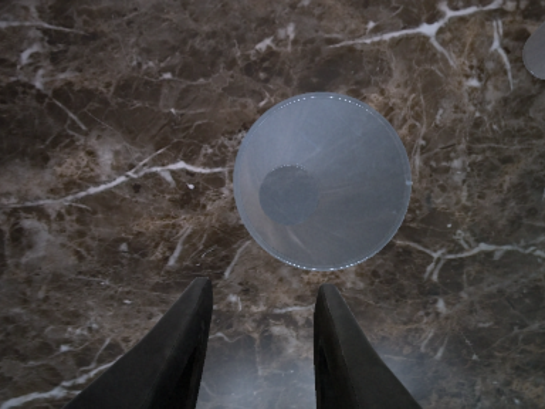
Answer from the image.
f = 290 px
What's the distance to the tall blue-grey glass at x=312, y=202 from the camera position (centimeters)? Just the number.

27

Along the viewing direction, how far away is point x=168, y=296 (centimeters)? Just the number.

27

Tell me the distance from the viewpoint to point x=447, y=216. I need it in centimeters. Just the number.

28

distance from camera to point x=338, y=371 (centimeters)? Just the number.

7

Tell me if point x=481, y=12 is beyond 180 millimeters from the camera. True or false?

True

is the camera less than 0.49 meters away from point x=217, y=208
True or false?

True

